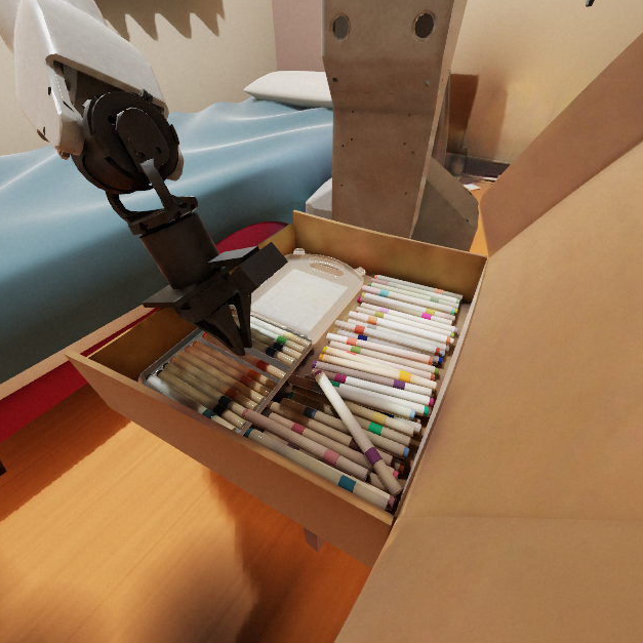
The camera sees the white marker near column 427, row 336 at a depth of 38.7 cm.
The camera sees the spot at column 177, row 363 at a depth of 36.3 cm.
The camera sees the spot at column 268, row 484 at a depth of 23.7 cm.
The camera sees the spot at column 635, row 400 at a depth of 12.5 cm.
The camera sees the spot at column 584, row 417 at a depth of 13.6 cm.
